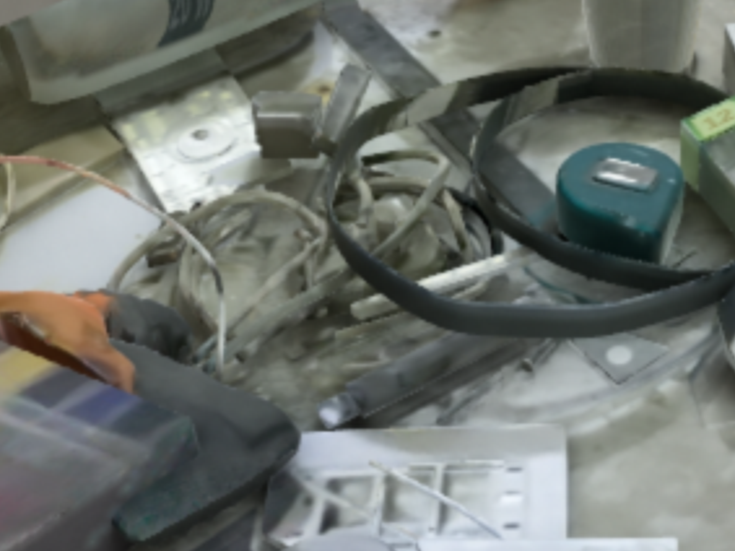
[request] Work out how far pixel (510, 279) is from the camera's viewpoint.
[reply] 30.4 inches
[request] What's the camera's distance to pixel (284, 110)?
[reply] 32.5 inches
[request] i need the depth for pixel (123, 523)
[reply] 25.8 inches
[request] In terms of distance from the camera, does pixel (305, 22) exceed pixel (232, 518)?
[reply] Yes
